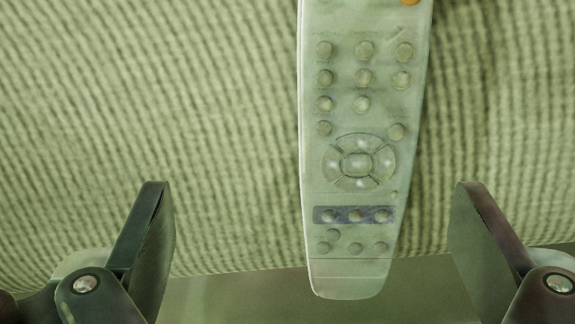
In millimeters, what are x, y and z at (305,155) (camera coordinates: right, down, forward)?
(7, -3, 207)

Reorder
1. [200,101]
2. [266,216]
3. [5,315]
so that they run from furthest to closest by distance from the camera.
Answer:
1. [266,216]
2. [200,101]
3. [5,315]

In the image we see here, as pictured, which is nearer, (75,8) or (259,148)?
(75,8)

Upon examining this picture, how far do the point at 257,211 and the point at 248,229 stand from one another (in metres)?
0.013

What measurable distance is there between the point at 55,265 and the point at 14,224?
0.103 ft

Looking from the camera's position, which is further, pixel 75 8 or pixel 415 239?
pixel 415 239

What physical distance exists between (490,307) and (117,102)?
170 mm

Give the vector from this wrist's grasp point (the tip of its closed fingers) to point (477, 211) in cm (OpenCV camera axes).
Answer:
(4.0, 0.4, -2.8)

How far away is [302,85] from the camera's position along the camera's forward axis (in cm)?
19.3

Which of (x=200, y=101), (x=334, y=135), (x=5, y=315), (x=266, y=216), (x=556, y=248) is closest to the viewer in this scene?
(x=5, y=315)

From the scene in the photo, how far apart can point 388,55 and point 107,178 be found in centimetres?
14.0

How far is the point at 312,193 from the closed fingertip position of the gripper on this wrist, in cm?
6.1

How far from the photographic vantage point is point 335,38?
0.603 ft

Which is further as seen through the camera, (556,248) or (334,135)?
(556,248)

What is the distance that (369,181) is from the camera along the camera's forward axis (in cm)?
21.1

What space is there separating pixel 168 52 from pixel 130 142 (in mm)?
46

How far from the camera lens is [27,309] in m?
0.103

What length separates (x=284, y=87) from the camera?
220 mm

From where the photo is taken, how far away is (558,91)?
0.217 metres

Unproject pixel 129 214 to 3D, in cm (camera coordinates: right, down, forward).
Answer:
(-3.8, 1.3, 12.6)

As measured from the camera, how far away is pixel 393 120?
0.653ft

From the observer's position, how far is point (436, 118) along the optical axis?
224mm

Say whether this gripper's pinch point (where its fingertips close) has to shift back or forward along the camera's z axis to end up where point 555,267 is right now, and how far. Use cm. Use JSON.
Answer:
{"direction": "back", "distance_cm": 5.1}

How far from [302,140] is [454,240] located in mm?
78

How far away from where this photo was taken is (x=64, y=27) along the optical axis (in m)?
0.209

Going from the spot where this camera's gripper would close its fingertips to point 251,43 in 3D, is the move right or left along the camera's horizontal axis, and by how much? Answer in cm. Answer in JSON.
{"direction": "left", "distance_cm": 2.2}

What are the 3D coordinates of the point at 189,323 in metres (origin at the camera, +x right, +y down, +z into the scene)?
(-0.158, 0.259, 0.837)
